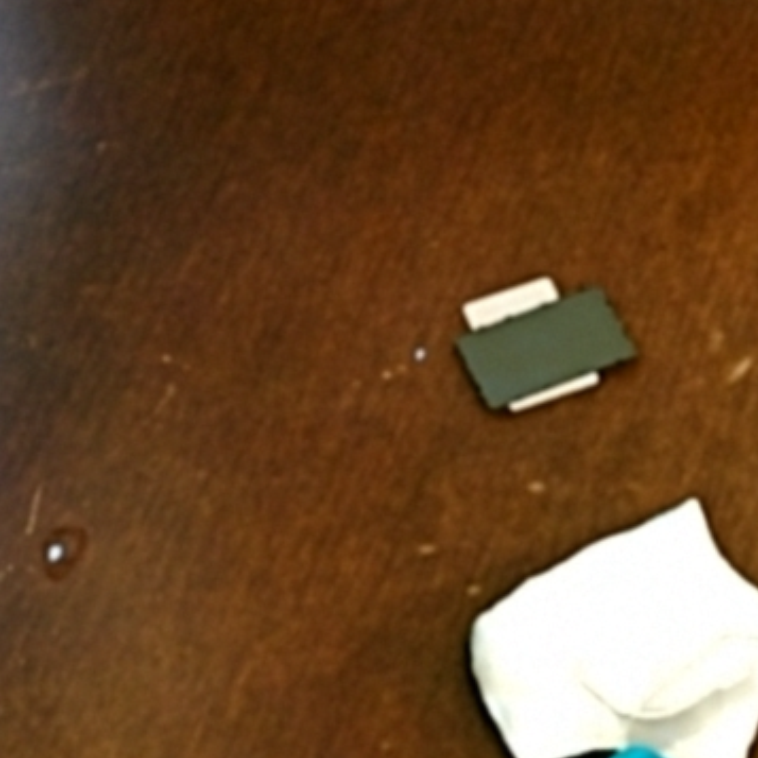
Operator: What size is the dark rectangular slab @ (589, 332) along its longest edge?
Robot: 0.10m
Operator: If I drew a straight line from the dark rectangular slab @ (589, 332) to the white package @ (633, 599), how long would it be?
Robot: 0.22m
